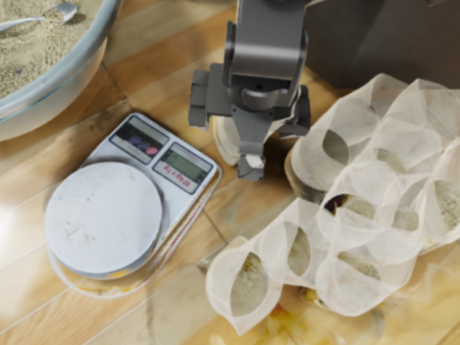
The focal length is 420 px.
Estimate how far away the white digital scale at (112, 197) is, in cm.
52.6
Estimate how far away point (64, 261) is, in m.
0.486
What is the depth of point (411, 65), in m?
0.590
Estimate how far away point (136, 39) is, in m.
0.677
